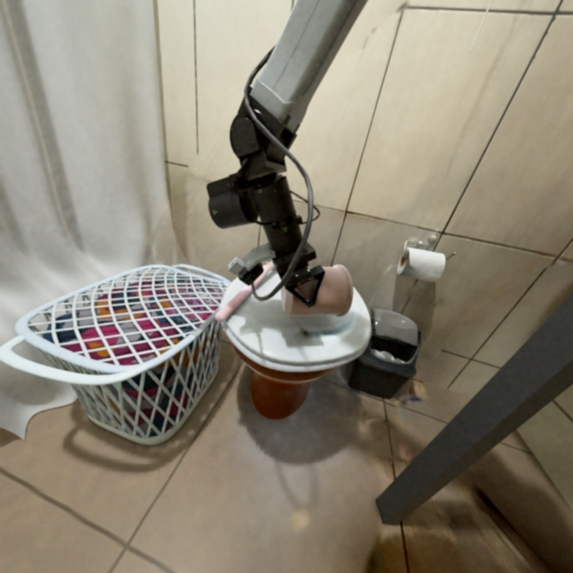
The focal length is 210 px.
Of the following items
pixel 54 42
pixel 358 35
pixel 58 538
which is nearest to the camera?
pixel 58 538

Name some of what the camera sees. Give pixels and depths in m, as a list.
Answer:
- white lattice (10, 358): 0.350 m
- white laundry basket (142, 438): 0.534 m
- pink handled brush (238, 297): 0.457 m
- toilet seat (286, 367): 0.373 m
- white toilet paper roll (424, 259): 0.637 m

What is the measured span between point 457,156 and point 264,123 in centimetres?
64.0

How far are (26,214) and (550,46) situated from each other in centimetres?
129.0

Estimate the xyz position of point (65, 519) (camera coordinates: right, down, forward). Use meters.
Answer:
(-0.448, 0.472, 0.426)

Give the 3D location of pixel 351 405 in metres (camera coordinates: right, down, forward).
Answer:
(0.236, 0.432, 0.759)

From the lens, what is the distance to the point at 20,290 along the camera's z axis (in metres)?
0.52

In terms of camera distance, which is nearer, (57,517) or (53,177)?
(57,517)

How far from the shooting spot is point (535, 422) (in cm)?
74.2

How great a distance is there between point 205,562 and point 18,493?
1.387ft

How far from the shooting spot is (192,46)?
660mm

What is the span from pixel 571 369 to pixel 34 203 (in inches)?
40.65

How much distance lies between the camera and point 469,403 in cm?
34.4

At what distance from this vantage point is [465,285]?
0.72m

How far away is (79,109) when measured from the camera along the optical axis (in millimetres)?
528

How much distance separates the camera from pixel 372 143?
63.6cm

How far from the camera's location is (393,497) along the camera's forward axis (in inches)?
18.80

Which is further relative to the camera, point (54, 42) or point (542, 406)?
point (54, 42)
